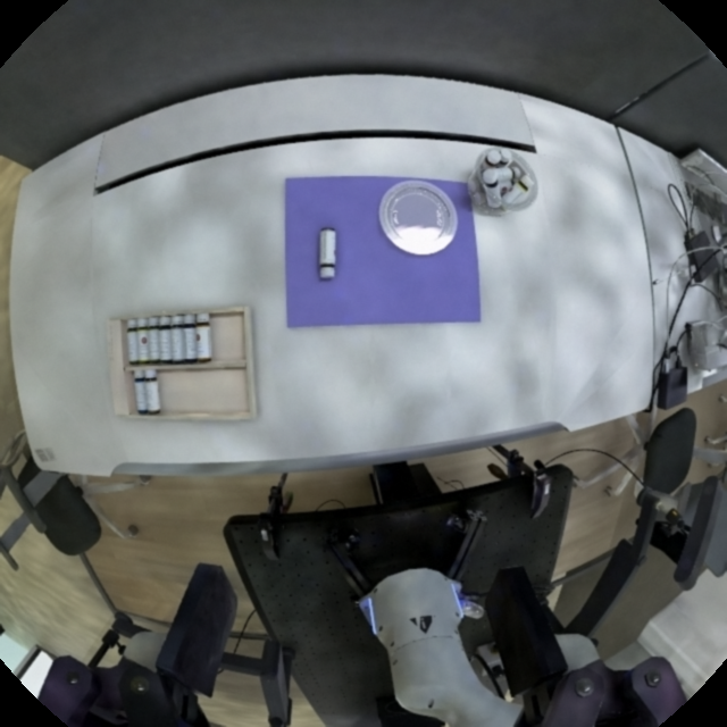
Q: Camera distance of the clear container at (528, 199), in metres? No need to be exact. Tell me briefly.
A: Depth: 0.44 meters.
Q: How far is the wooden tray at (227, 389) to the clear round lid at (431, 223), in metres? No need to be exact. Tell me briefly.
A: ~0.44 meters
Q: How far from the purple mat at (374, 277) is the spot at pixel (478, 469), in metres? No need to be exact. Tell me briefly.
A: Just about 1.16 meters.
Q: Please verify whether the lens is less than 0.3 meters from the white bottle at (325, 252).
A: No
